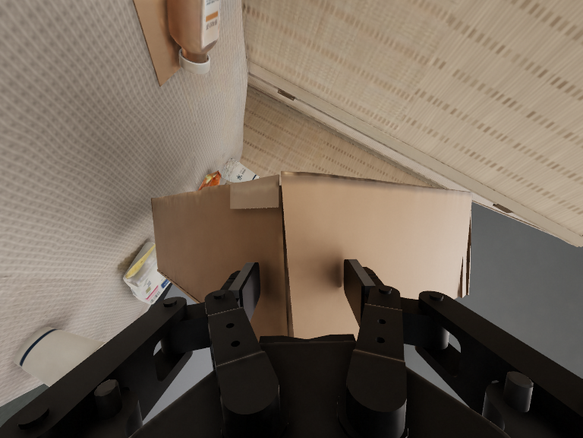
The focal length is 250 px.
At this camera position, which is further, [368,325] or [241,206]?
[241,206]

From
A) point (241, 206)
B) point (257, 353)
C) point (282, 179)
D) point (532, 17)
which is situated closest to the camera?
point (257, 353)

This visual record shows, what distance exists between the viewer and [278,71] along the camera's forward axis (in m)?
0.577

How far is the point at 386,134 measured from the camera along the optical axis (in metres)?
0.596

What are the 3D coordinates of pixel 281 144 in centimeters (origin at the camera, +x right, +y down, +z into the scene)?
(-4.3, -31.3, 105.0)

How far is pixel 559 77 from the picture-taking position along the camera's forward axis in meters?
0.429

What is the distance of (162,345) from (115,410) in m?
0.037

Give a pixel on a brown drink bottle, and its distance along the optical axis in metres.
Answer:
[203,26], 0.300 metres

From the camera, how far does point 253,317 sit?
0.550 ft

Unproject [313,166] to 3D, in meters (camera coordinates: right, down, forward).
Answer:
(0.091, -0.222, 1.054)

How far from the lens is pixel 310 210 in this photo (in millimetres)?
132

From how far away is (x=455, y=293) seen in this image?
0.274 meters

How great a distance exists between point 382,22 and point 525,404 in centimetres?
57.0

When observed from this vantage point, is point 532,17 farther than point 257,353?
Yes

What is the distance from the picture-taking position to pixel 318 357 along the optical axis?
0.236 ft

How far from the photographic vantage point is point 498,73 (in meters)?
0.451

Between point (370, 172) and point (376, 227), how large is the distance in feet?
3.218

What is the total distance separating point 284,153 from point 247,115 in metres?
0.218
